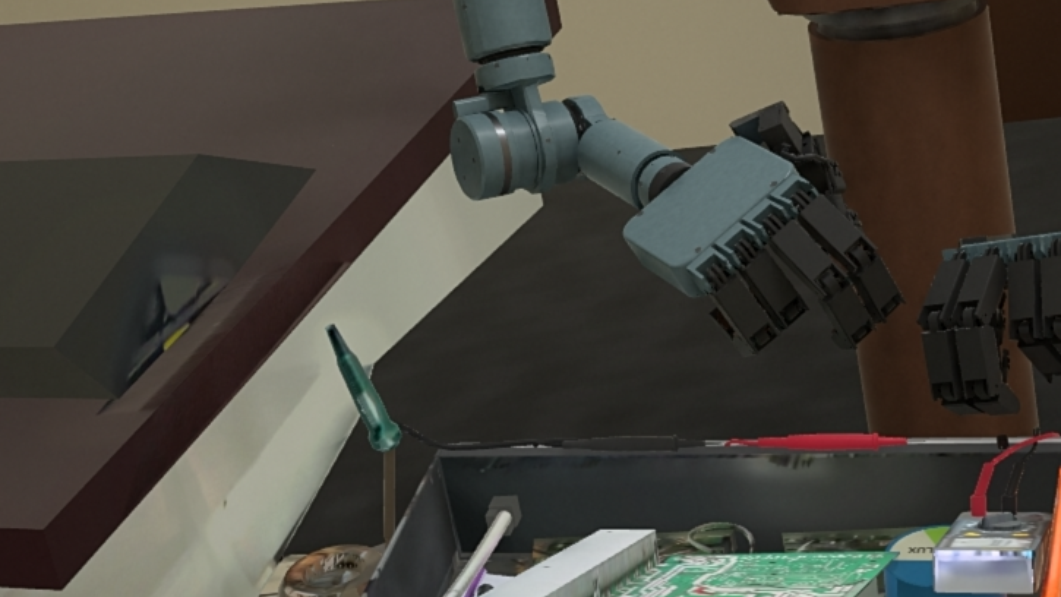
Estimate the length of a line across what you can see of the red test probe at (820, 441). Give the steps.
True size ≈ 10.6 cm
Opposite edges: (758, 441), (907, 441)
Size in pixels = 907 - 758 = 149 px
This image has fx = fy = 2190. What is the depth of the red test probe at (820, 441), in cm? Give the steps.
Depth = focal length · true size / size in pixels = 2190 · 10.6 / 149 = 155.8 cm
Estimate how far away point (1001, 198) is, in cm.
191.2
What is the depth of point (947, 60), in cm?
183.7
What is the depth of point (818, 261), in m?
1.404
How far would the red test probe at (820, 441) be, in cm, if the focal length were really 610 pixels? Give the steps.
Depth = focal length · true size / size in pixels = 610 · 10.6 / 149 = 43.4 cm
